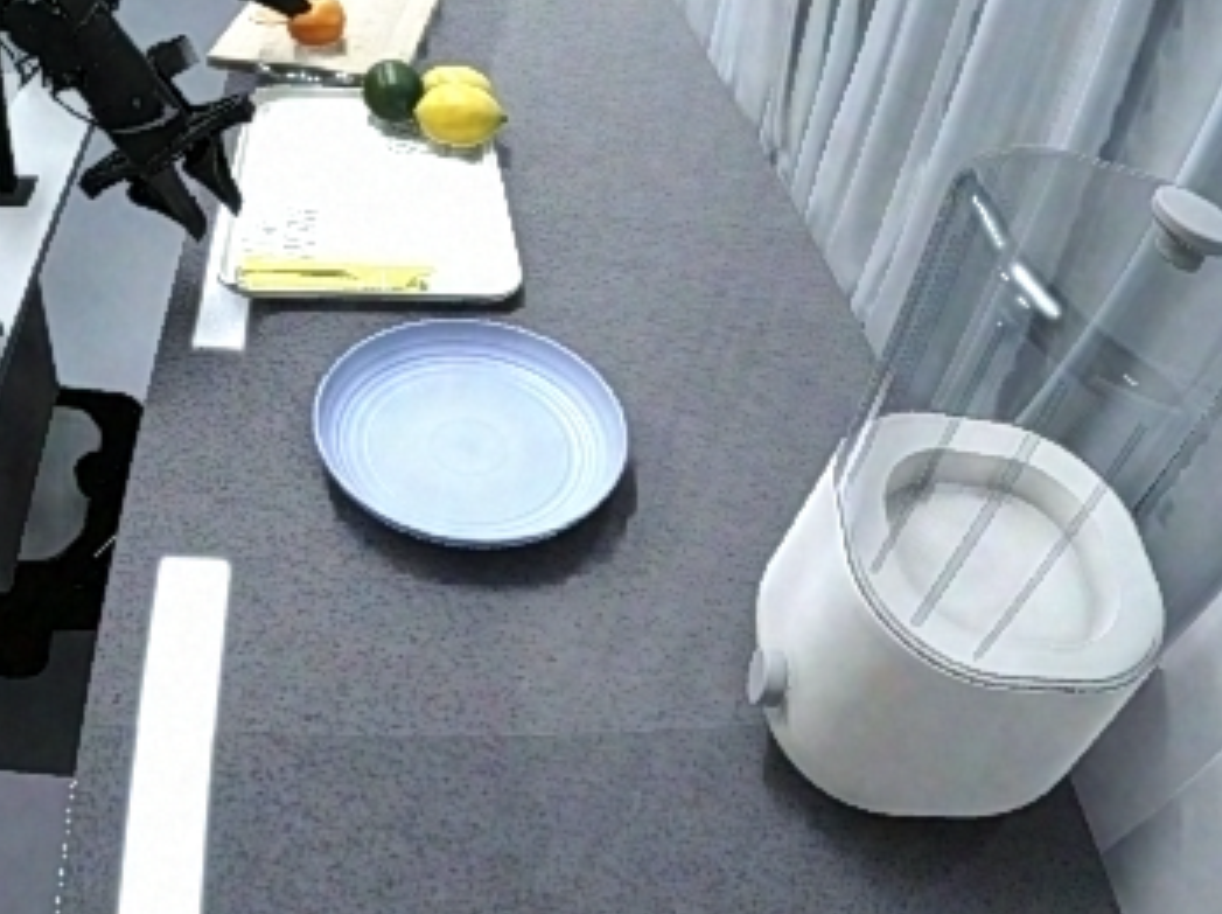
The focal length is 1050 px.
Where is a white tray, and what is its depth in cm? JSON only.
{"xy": [288, 166], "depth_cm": 100.5}
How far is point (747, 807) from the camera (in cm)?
55.2
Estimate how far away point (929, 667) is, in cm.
45.0
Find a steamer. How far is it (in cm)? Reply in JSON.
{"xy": [891, 698], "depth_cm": 47.2}
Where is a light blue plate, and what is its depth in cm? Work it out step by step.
Location: (460, 386)
Endpoints: (316, 434), (625, 434)
Apparent span = 625 - 316 = 309 px
Real span: about 21.8 cm
Depth = focal length * real span / apparent span = 1050 * 21.8 / 309 = 74.1 cm
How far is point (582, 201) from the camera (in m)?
1.03
